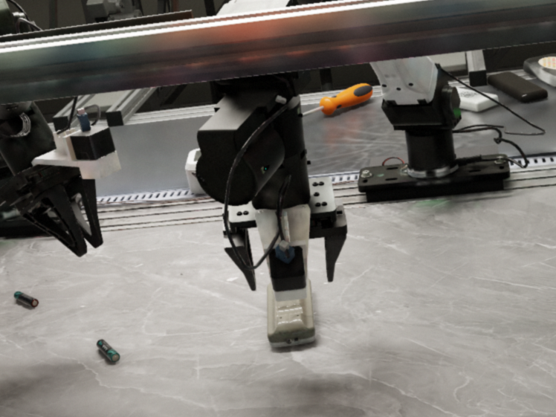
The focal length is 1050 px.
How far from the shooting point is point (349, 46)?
1.824 feet

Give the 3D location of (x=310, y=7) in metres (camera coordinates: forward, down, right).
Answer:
(0.571, -0.109, 0.018)

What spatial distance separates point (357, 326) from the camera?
107.6 centimetres

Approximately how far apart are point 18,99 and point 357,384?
1.608ft

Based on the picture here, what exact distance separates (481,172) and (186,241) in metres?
0.397

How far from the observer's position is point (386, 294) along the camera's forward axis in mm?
1135

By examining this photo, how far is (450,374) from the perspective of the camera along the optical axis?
0.960 m

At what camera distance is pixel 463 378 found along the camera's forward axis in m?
0.949

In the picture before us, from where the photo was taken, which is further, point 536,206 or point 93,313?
point 536,206

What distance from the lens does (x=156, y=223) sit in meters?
1.448

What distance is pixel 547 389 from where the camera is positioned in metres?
0.912

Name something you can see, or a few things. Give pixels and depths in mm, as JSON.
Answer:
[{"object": "beige remote control", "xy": [285, 319], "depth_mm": 1068}, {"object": "orange screwdriver", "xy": [325, 103], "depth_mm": 1774}, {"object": "black rounded block", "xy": [512, 81], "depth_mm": 1755}]

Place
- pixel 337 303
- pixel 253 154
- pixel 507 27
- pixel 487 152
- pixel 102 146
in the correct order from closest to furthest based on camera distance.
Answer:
pixel 507 27 < pixel 253 154 < pixel 102 146 < pixel 337 303 < pixel 487 152

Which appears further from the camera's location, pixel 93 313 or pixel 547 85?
pixel 547 85

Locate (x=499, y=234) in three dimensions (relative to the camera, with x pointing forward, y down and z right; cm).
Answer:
(123.7, 3.1, 26.4)

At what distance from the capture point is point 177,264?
4.286 feet

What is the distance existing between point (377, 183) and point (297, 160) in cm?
43.7

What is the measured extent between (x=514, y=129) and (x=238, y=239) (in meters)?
0.702
